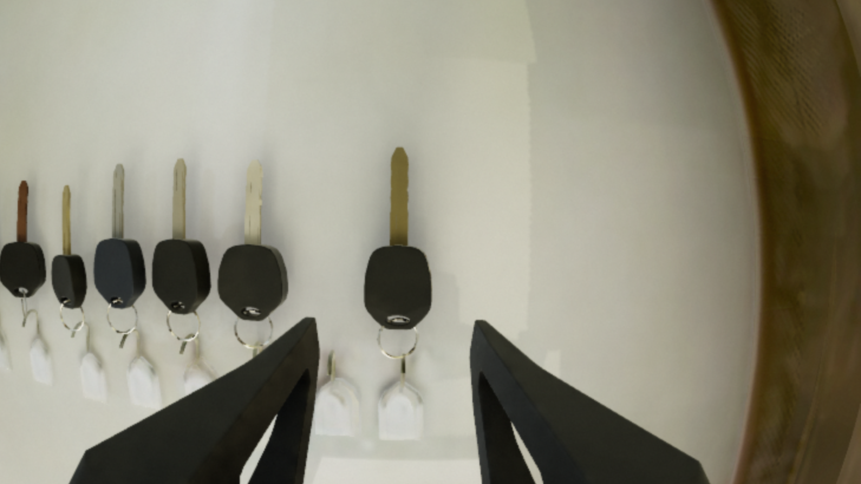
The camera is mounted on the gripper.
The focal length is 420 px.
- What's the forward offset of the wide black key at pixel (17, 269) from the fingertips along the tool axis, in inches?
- 2.7 in
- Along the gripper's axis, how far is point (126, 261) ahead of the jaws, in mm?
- 65 mm
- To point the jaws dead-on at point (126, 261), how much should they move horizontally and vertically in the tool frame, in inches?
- Left: 5.4 in, then down: 0.6 in
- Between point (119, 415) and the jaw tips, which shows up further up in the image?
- The jaw tips
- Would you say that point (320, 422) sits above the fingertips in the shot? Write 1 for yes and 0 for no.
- 0
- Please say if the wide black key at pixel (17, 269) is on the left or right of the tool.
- Left
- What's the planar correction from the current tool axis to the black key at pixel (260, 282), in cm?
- Left: 6.4 cm, then down: 2.5 cm
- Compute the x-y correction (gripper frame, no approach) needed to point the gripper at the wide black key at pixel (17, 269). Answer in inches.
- Left: 9.8 in, then down: 0.9 in
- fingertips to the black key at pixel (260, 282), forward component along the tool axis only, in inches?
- 2.5 in
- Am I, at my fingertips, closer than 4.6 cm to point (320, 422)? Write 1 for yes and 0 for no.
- 0
